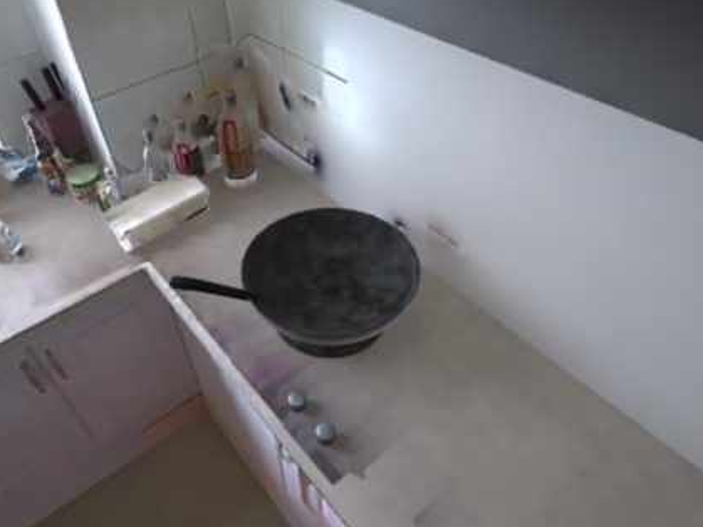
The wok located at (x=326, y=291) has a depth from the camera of 47.0 inches.
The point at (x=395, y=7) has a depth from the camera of 36.5 inches.
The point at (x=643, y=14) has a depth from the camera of 19.6 inches.
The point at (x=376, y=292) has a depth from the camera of 46.3 inches.
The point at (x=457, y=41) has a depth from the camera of 36.3 inches.
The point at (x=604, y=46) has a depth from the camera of 24.1 inches.
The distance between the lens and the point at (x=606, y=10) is 20.8 inches.
